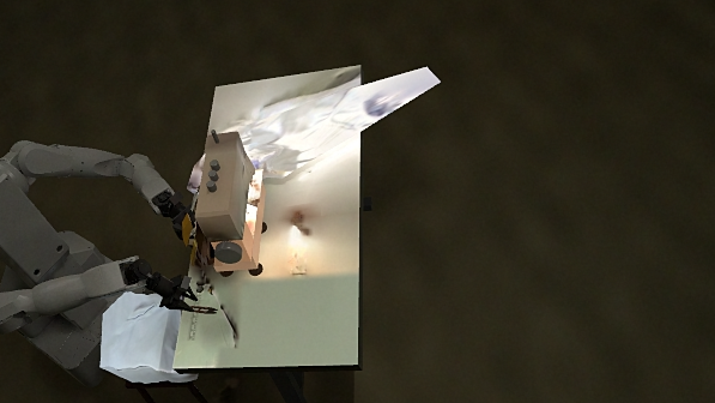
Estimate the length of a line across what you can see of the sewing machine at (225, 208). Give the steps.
Real size: about 44.6 cm
Opposite edges: (220, 273), (232, 132)
Size in pixels = sqrt((232 - 220)^2 + (273 - 132)^2) = 142 px
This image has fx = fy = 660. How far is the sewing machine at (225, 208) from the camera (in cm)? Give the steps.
Depth = focal length * real size / size in pixels = 660 * 44.6 / 142 = 207.3 cm
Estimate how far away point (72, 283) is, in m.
1.979
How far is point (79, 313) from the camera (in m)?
2.779
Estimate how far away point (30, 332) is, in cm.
284.9
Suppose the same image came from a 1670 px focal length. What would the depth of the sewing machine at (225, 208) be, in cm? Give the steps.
Depth = focal length * real size / size in pixels = 1670 * 44.6 / 142 = 524.5 cm
